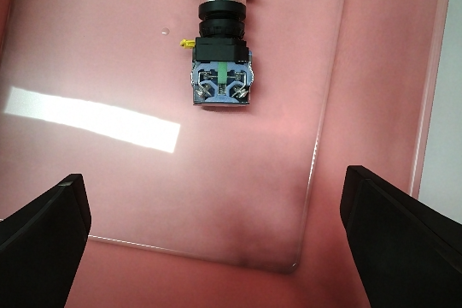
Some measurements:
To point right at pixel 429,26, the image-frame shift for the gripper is up.
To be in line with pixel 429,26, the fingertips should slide 8.8 centimeters right.
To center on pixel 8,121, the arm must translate left.
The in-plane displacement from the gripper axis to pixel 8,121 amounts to 13.0 centimeters left and 2.7 centimeters down.
